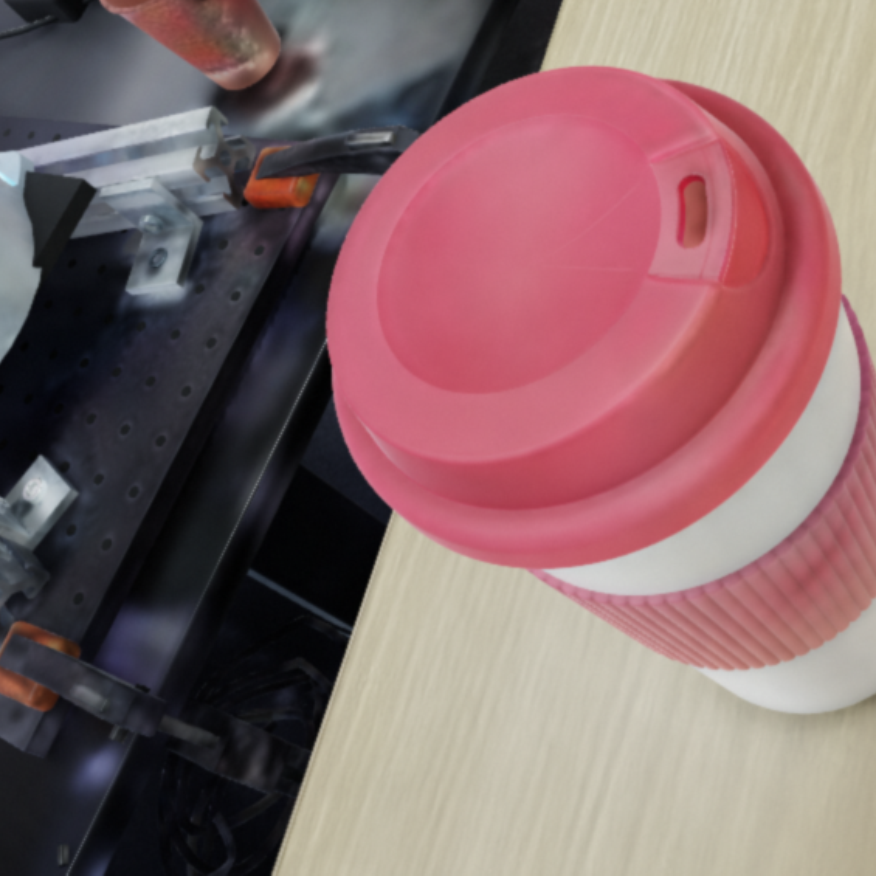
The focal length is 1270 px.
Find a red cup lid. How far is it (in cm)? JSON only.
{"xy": [672, 309], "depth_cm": 19.2}
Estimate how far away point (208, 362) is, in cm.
58.5
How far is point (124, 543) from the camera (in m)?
0.553
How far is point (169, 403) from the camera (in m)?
0.584
